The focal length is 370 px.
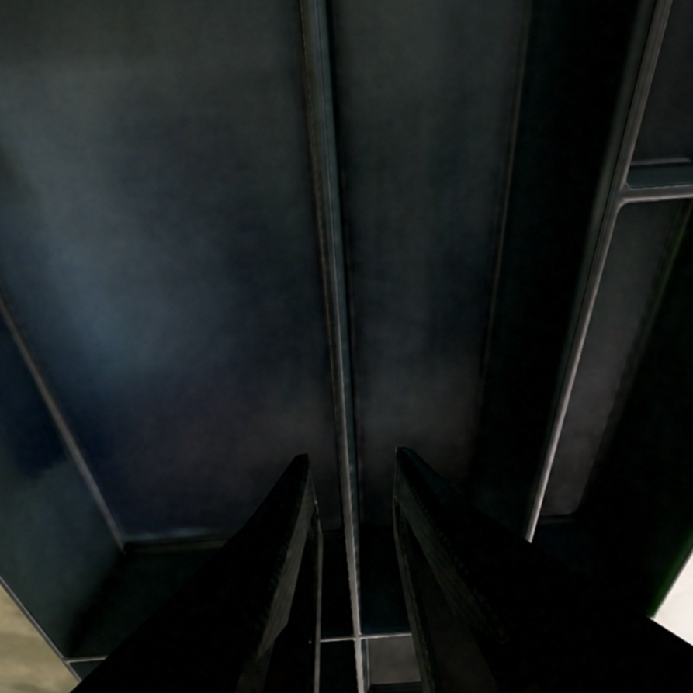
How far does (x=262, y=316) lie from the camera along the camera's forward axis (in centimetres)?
10.2

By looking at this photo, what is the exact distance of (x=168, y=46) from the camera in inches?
3.04

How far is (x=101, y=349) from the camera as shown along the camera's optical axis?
104 mm

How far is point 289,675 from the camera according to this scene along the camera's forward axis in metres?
0.068

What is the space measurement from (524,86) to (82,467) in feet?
0.529

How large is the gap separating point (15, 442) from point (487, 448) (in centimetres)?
13.5

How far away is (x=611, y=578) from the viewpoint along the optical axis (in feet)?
0.395

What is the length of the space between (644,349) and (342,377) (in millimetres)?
96

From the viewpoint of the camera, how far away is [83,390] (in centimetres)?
10.9

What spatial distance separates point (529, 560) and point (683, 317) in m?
0.086

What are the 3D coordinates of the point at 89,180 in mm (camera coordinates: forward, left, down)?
(86, 59, -38)

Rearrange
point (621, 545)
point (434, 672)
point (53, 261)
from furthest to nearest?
1. point (621, 545)
2. point (53, 261)
3. point (434, 672)

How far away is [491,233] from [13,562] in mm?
151

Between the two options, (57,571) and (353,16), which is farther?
(57,571)

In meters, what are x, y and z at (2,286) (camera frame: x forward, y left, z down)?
(0.095, 0.089, -0.015)

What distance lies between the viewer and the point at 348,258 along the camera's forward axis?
97 mm

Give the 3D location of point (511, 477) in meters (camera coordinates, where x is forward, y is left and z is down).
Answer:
(0.099, -0.045, 0.036)

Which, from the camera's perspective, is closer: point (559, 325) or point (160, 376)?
point (559, 325)

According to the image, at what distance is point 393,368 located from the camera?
11.1 centimetres

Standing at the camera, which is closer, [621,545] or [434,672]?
[434,672]

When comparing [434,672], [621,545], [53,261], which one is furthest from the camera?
[621,545]

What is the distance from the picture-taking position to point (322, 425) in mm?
119

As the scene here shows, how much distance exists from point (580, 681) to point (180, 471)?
12.1 centimetres
